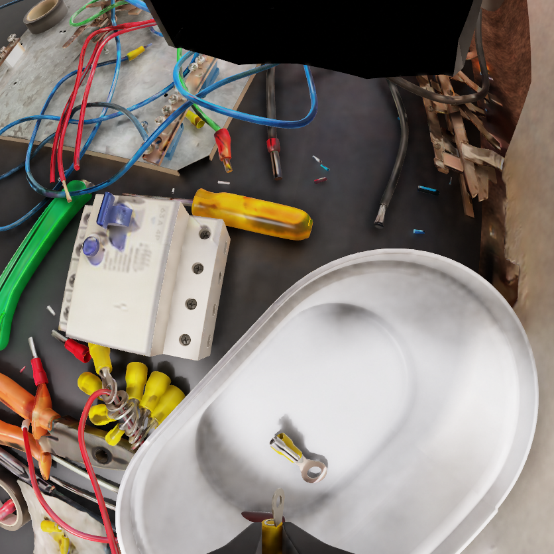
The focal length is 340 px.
what is distance of the orange pliers at (43, 413) to the camera
I need it in inches. Format: JSON
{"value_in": 7.1}

Let me know the depth of the red wire at (139, 24). I need it in inches. Format: JSON
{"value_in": 8.7}

How far back from the lens is the white circuit breaker at (146, 299)? I need it in inches. Format: JSON
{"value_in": 5.8}

camera to the comb busbar at (472, 171) distance pls
I need it in inches. Format: JSON
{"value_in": 8.0}

Do you think the point at (340, 347) or the point at (122, 286) is closer to the camera? Format: JSON
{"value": "point at (122, 286)"}

